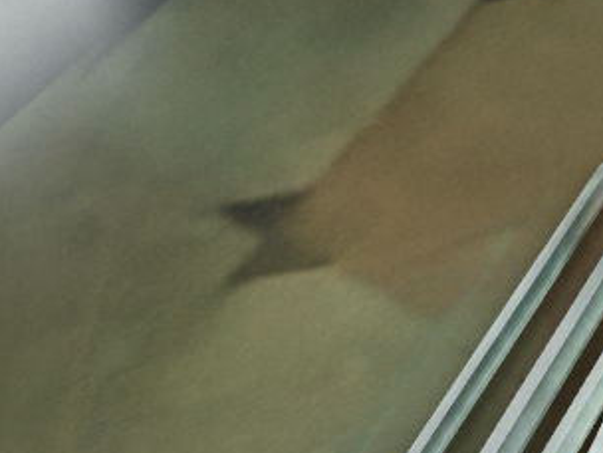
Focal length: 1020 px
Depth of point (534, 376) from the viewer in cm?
about 56.6 cm
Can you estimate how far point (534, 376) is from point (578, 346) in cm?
about 3.1 cm
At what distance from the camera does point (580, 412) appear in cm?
about 55.1 cm
